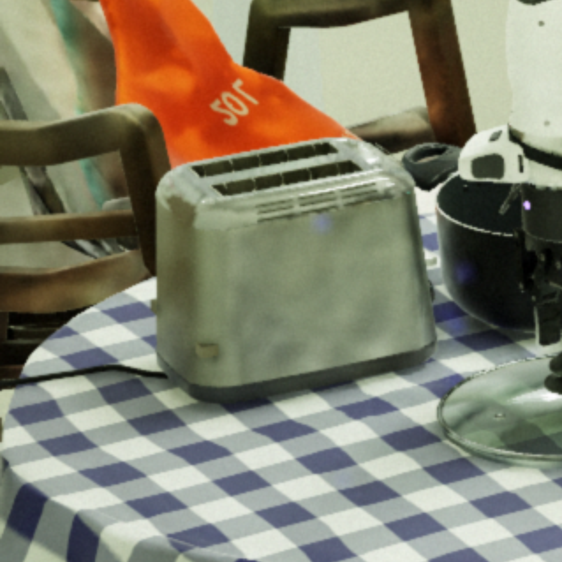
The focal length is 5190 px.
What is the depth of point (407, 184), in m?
4.582
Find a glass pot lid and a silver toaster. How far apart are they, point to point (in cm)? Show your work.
Glass pot lid: at (511, 400), depth ≈ 447.3 cm
Silver toaster: at (307, 247), depth ≈ 454.3 cm
Difference across the image ≈ 22.4 cm
Depth difference = 454.3 − 447.3 = 7.0 cm
Total distance = √(difference across the image² + depth difference²) = √(22.4² + 7.0²) = 23.5 cm
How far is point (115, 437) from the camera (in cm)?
450.5
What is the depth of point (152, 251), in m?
5.217
